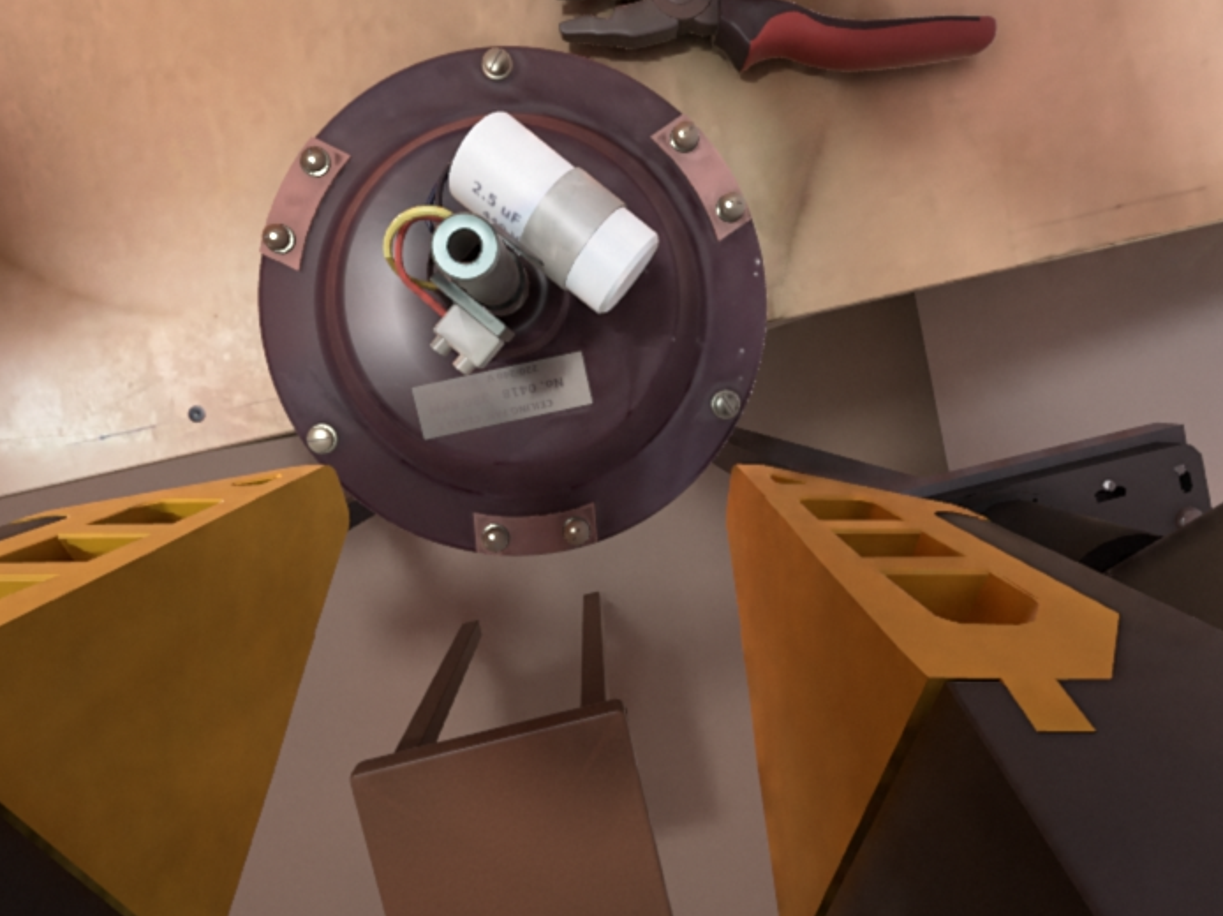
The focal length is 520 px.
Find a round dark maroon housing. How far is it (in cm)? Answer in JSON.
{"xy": [416, 259], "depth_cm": 16.7}
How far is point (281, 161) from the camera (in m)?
0.231
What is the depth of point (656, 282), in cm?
17.1
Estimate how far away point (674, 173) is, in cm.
18.8
